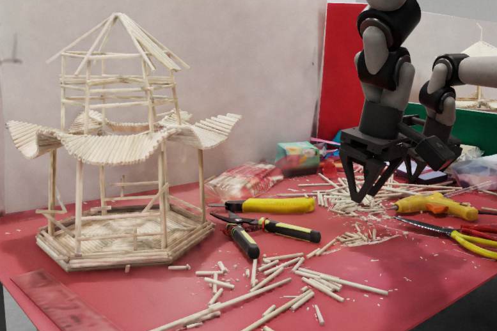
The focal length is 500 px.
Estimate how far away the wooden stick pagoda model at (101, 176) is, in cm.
66.2
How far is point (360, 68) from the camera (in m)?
0.64
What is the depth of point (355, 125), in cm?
127.7
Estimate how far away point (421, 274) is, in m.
0.63
